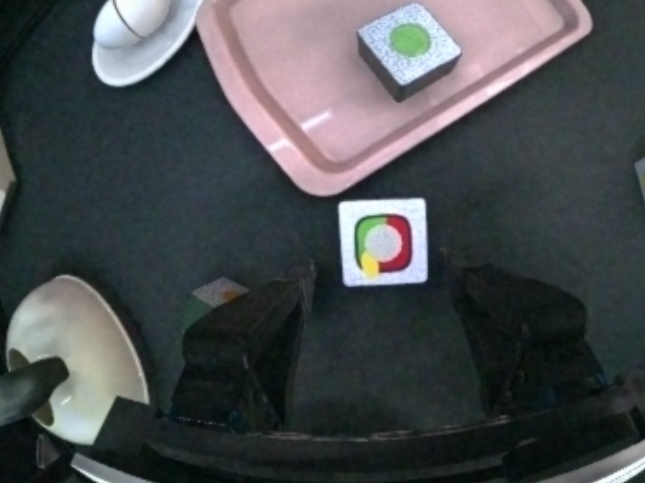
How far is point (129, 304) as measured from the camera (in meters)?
0.183

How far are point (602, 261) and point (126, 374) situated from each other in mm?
293

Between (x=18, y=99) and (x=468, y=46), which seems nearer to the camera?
(x=468, y=46)

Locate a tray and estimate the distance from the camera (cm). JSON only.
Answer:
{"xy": [317, 129], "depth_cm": 15.2}

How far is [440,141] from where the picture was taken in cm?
14.6

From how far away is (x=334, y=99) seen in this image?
150 millimetres

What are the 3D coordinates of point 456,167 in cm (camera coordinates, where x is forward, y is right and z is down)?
(14.7, 6.7, -3.6)

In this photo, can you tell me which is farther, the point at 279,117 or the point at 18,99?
the point at 18,99

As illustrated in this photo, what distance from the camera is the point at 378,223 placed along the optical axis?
0.438 ft

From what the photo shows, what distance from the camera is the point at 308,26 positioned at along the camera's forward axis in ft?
0.485

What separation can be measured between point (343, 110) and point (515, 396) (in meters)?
0.142

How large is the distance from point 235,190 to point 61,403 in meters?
0.165

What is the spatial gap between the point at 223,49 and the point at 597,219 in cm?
23.4

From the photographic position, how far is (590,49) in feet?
0.406

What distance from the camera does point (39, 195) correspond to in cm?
19.3

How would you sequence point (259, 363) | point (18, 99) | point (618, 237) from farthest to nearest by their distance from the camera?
point (18, 99), point (618, 237), point (259, 363)

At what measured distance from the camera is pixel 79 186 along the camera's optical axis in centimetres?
18.3

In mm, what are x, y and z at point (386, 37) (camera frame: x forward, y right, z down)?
(122, 28, -93)
